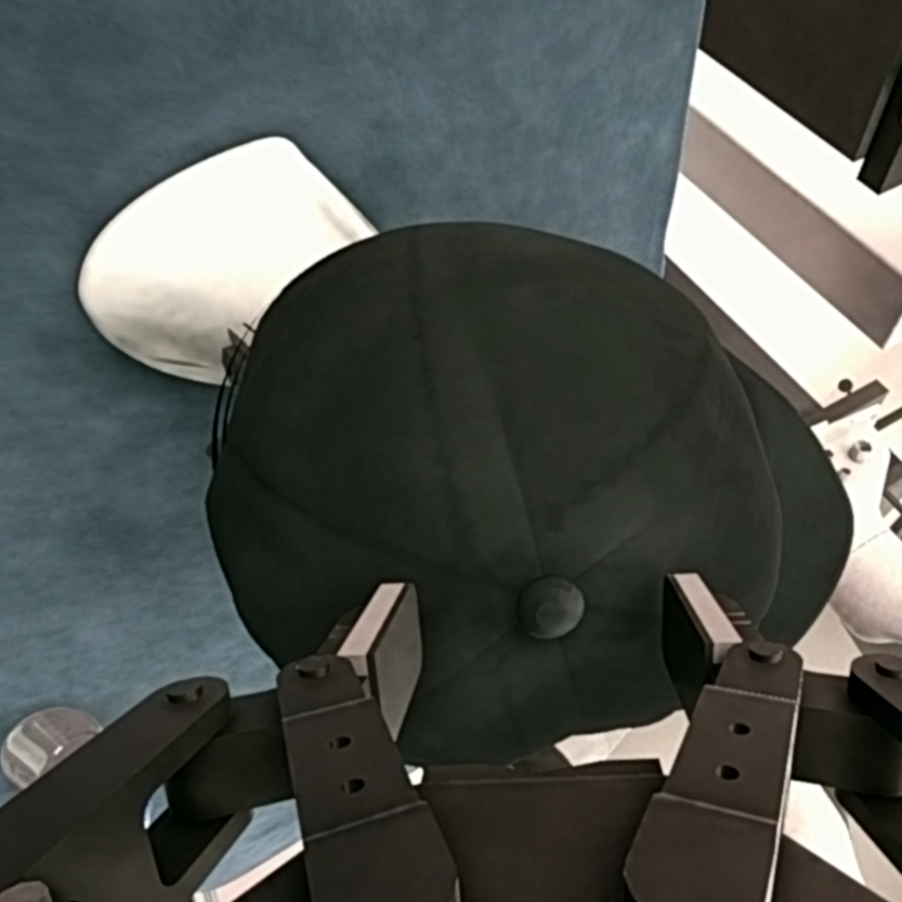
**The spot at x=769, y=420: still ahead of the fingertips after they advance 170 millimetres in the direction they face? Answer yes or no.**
No.

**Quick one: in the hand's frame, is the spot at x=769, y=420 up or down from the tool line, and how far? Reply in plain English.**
To line the gripper up with the spot at x=769, y=420 in its own frame, it must move 30 millimetres up.

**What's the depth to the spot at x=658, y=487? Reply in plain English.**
From the viewpoint of this photo, the spot at x=658, y=487 is 154 millimetres away.

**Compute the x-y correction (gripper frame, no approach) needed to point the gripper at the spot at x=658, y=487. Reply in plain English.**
The end effector points straight at the spot at x=658, y=487 after shifting 28 millimetres right and 29 millimetres up.

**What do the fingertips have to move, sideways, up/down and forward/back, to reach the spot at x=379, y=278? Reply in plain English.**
Using the gripper's own axes, the move from the fingertips to the spot at x=379, y=278 is 43 millimetres left, 76 millimetres up and 53 millimetres forward.

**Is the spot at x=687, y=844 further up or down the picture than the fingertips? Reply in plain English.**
In the picture, the spot at x=687, y=844 appears further down.

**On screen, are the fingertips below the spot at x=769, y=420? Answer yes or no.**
Yes.

